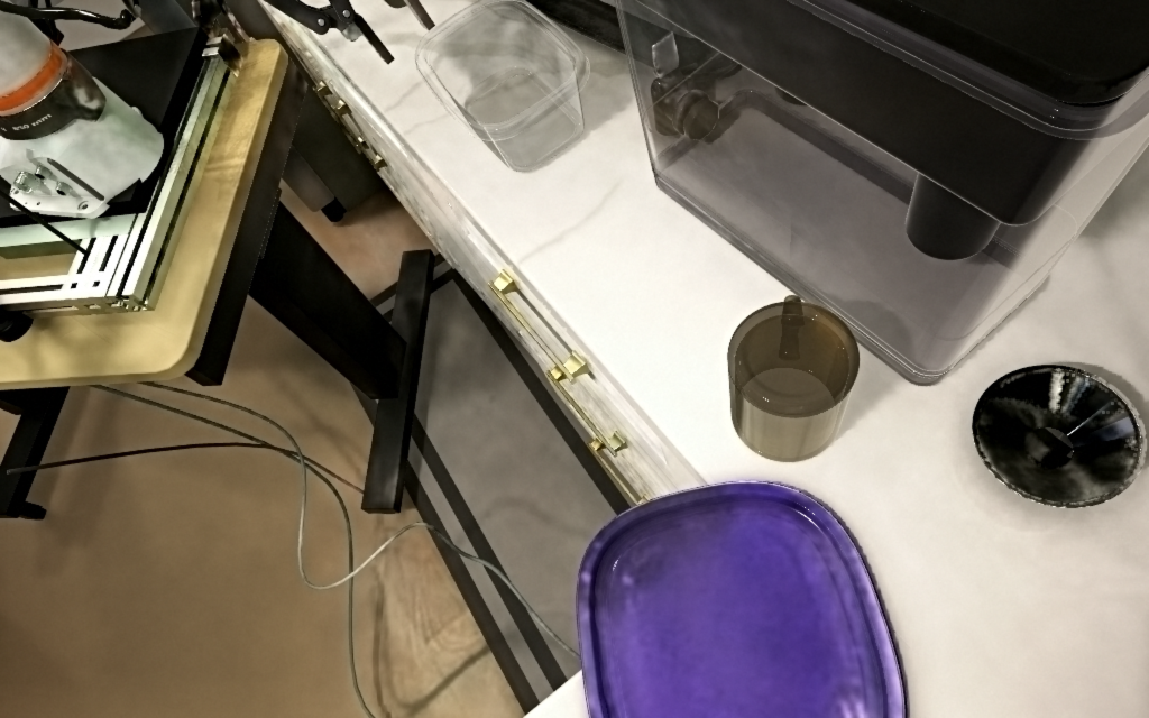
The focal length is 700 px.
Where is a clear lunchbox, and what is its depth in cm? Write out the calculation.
Pixel: (538, 93)
Endpoints: (450, 16), (575, 141)
Size in pixels = sqrt((575 - 450)**2 + (141 - 16)**2) = 177 px
Actual size ~ 15.6 cm
Depth = focal length * actual size / size in pixels = 700 * 15.6 / 177 = 61.7 cm
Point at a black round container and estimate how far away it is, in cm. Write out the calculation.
Pixel: (1050, 432)
Endpoints: (1042, 503), (1076, 368)
Size in pixels = sqrt((1076 - 1042)**2 + (503 - 368)**2) = 139 px
Actual size ~ 8.1 cm
Depth = focal length * actual size / size in pixels = 700 * 8.1 / 139 = 40.8 cm
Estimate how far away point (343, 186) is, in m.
1.853
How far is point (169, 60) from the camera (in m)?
1.023
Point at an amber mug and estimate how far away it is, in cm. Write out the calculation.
Pixel: (773, 352)
Endpoints: (727, 358), (849, 399)
Size in pixels = sqrt((849 - 727)**2 + (399 - 358)**2) = 129 px
Actual size ~ 6.8 cm
Depth = focal length * actual size / size in pixels = 700 * 6.8 / 129 = 36.9 cm
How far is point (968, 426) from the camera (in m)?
0.430
